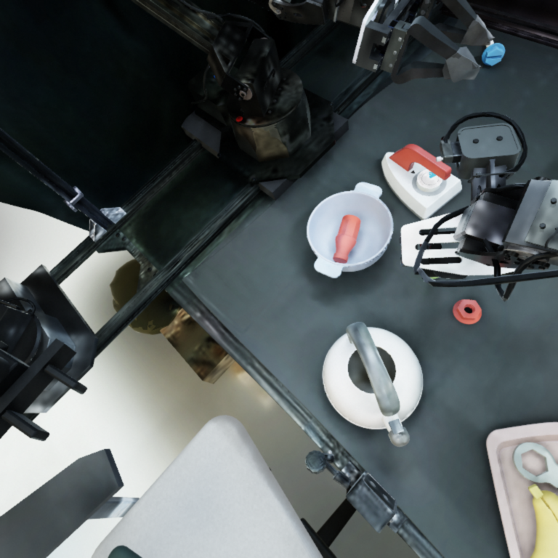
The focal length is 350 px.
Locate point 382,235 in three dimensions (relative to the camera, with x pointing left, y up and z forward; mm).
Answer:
(-150, 64, 512)

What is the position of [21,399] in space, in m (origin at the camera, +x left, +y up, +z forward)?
(0.241, -0.113, 0.330)

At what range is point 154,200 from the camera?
26.29 inches

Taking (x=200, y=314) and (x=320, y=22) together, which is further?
(x=200, y=314)

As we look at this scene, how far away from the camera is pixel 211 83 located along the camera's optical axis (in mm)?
638

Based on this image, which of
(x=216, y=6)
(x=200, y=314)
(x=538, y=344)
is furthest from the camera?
(x=216, y=6)

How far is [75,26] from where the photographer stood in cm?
46.0

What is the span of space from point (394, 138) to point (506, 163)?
0.31 m

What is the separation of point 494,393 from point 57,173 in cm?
69.3

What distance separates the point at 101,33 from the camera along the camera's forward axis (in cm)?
49.1

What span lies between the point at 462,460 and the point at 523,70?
62.4 cm

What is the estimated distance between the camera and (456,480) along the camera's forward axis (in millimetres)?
399

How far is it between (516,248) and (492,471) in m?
0.29

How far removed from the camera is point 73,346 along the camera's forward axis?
1.782 feet

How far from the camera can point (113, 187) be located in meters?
0.62

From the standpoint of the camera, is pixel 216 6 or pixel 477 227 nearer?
pixel 477 227

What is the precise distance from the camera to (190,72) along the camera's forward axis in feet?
2.13
